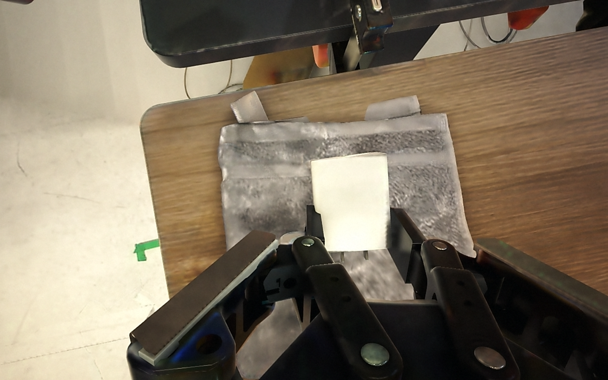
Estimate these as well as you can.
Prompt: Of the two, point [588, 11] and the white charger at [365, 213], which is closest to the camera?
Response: white charger at [365, 213]

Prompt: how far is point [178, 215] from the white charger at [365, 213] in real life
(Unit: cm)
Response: 14.5

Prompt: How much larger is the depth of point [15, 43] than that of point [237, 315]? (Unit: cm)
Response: 84.6

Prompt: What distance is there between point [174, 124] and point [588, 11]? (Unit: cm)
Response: 41.0

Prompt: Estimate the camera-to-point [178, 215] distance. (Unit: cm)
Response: 23.0

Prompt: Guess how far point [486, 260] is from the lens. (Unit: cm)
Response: 11.4

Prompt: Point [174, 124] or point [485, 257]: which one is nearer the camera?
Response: point [485, 257]

